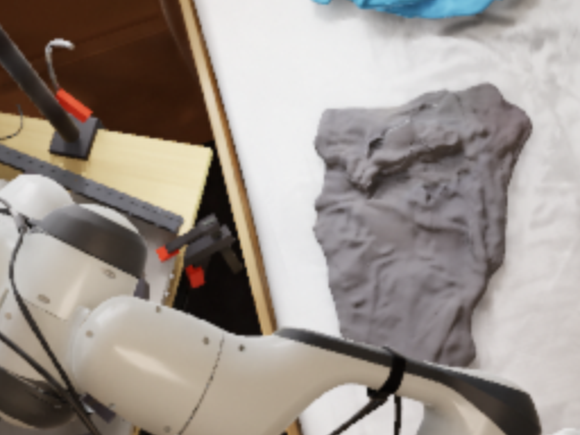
Tell me the distance from the viewpoint to the point at (479,164).
Answer:
It's about 5.8 ft away.
Which one's further back, the point at (116,408) or the point at (558,130)?
Answer:
The point at (558,130) is more distant.
Which is closer to where the photo was taken from, the point at (37,322) or the dark gray shirt near (420,291)?
Answer:
The point at (37,322) is nearer.
Tell me the distance from the viewpoint to the point at (239,352).
Answer:
Looks like 3.2 ft.
Give me the range from the camera to the point at (266,250).
Answer:
5.9 ft.
How far back from the lens is the point at (288,402)?
Answer:
About 3.2 ft.
